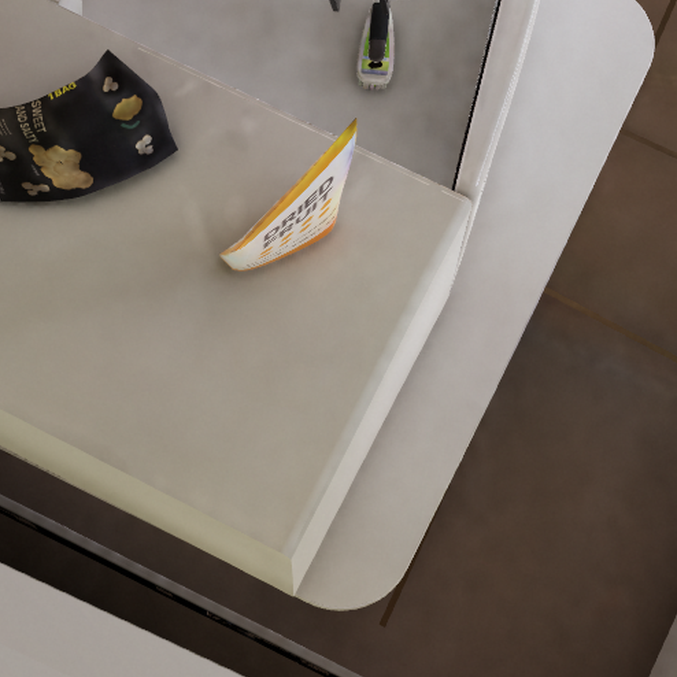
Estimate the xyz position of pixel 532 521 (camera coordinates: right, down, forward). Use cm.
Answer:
(29.4, 27.7, 243.1)

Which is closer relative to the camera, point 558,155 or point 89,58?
point 89,58

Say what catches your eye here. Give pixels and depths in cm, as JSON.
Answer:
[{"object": "dark patterned package", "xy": [28, 154], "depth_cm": 138.8}]

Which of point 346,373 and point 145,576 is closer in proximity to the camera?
point 346,373

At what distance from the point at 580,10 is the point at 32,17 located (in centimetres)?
67.4

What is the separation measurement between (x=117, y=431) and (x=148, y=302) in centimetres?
11.8

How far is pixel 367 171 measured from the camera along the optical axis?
1.440m

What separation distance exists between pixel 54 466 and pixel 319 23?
23.66 inches

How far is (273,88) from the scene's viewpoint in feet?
5.896

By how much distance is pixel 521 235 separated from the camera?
5.767ft

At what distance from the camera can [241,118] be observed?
4.762 feet

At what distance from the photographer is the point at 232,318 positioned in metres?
1.400

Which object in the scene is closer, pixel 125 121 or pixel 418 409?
pixel 125 121

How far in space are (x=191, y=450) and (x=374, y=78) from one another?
1.917 feet

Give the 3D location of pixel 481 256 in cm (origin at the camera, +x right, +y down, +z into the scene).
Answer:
(15.7, -9.0, 175.0)

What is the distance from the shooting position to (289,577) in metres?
1.484

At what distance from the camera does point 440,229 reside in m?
1.428

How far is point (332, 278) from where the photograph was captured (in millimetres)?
1412
